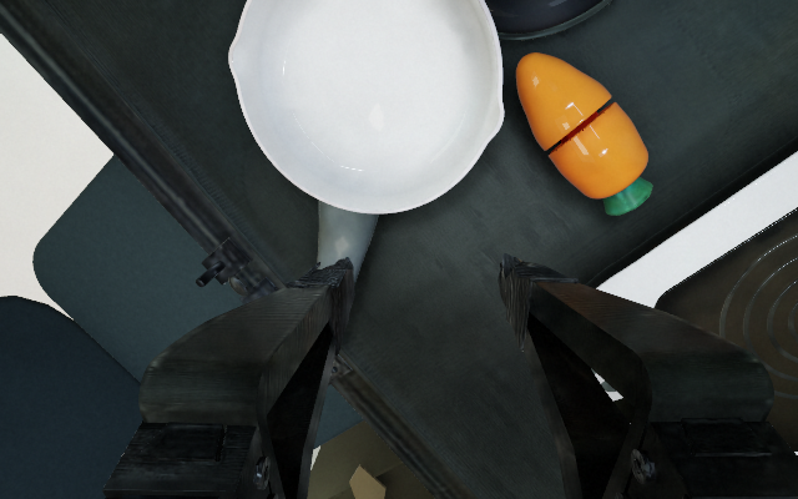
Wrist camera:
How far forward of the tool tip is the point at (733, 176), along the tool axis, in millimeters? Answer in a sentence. The fingertips would draw level with the point at (733, 176) after a forward move of 78 millimeters.
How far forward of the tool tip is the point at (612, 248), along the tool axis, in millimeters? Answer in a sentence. The fingertips would draw level with the point at (612, 248) after a forward move of 76 millimeters.
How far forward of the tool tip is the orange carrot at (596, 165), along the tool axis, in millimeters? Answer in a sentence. The fingertips would draw level with the orange carrot at (596, 165) after a forward move of 56 millimeters.
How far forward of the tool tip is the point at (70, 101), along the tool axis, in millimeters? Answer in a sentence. The fingertips would draw level with the point at (70, 101) after a forward move of 134 millimeters.
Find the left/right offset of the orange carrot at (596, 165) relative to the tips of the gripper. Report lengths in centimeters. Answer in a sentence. To be in line with the orange carrot at (596, 165), the fingertips should slide 7.3 centimeters to the right.
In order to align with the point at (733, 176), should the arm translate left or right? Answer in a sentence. Relative to the end effector, the point at (733, 176) falls on the right.
